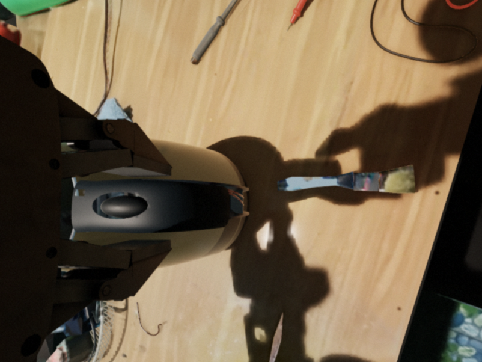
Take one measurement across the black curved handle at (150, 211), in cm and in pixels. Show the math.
Actual size ≈ 3.3 cm
Edge pixels: (150, 178), (150, 232)
Apparent size = 232 - 178 = 54 px
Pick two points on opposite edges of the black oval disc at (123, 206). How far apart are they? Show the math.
Actual size ≈ 2.9 cm
Edge pixels: (100, 206), (147, 206)
Apparent size = 147 - 100 = 47 px
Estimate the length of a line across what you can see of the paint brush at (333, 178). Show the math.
Actual size ≈ 14.5 cm
Edge pixels: (285, 178), (414, 178)
Apparent size = 414 - 285 = 129 px
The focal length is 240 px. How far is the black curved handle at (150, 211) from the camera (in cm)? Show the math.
Depth = focal length * actual size / apparent size = 240 * 3.3 / 54 = 14.7 cm
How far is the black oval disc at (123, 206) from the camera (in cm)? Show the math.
Depth = focal length * actual size / apparent size = 240 * 2.9 / 47 = 14.8 cm
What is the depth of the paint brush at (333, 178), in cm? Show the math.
Depth = focal length * actual size / apparent size = 240 * 14.5 / 129 = 27.0 cm
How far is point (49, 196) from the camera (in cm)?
6.6
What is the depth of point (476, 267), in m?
0.596
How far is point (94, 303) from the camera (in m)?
0.435
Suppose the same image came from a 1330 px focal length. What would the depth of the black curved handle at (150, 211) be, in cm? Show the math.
Depth = focal length * actual size / apparent size = 1330 * 3.3 / 54 = 81.3 cm
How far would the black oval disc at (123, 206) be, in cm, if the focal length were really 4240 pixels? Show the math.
Depth = focal length * actual size / apparent size = 4240 * 2.9 / 47 = 261.6 cm
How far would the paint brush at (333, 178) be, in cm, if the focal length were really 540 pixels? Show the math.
Depth = focal length * actual size / apparent size = 540 * 14.5 / 129 = 60.7 cm
